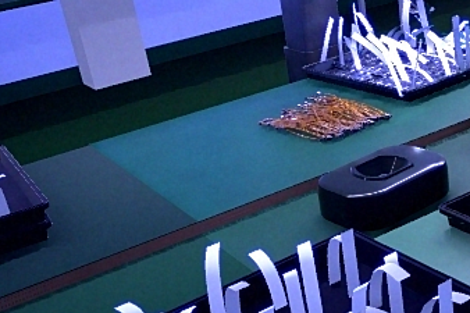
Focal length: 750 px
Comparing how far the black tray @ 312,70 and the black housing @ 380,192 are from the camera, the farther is the black tray.
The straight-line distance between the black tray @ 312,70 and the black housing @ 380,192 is 0.83 m.
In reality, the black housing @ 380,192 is 0.23 m wide.
